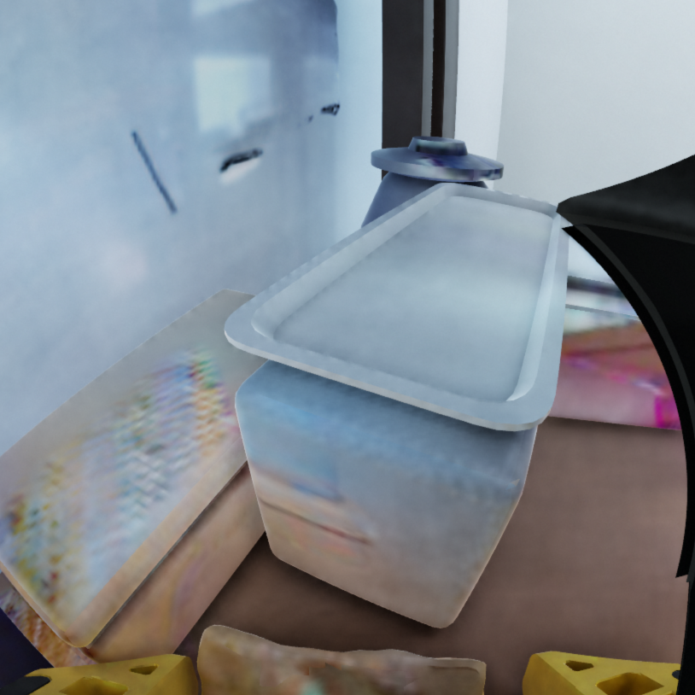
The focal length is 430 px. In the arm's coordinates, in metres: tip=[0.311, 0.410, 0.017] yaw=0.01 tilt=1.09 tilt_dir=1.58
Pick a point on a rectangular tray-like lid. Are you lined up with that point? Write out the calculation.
Rectangular tray-like lid: at (488, 262)
Going straight down, the gripper lands at: (358, 691)
Offset right in the picture ≈ 0.041 m
Offset up in the picture ≈ 0.102 m
Picture right, in the arm's axes = (cos(yaw), sin(yaw)) = (cos(0.01), sin(0.01)) = (1.000, 0.010)
Picture up, in the arm's axes = (-sin(yaw), cos(yaw)) = (-0.010, 1.000)
Move = offset right × picture right + offset up × picture up = 0.041 × (1.000, 0.010) + 0.102 × (-0.010, 1.000) = (0.040, 0.102) m
Target = tip + move = (0.311, 0.410) + (0.040, 0.102) = (0.351, 0.512) m
Distance to move = √(0.040² + 0.102²) = 0.110 m
Lined up (within 0.02 m)? 0.110 ≥ 0.02, so no
